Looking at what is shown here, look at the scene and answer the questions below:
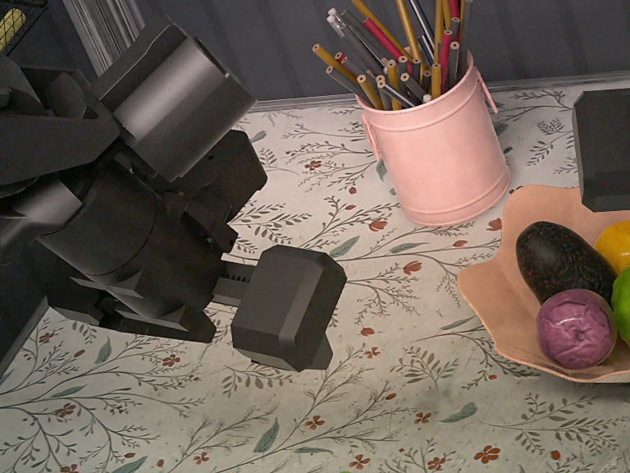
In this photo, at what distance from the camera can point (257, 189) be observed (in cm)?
101.0

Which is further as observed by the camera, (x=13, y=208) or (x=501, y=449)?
(x=501, y=449)

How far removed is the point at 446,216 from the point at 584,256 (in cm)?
22.4

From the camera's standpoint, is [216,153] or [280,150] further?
[280,150]

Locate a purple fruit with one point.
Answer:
(579, 319)

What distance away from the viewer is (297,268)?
953 mm

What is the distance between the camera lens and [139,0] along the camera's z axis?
1.728 m

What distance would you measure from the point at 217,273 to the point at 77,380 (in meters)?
0.502

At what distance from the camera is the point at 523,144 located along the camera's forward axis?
4.956 feet

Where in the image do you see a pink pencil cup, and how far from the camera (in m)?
[450,139], 1.411 m

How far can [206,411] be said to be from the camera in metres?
1.373

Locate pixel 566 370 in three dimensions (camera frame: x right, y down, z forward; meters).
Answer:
(0.168, 0.090, 1.223)

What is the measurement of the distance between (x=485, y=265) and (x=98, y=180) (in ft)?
1.489

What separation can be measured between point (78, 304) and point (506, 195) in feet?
1.710

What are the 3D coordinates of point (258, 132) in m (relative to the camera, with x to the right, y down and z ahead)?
(-0.051, -0.095, 1.671)

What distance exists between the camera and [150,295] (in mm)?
964

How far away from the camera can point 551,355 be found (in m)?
1.199

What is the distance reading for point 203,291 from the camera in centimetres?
98.0

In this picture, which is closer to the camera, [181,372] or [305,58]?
[181,372]
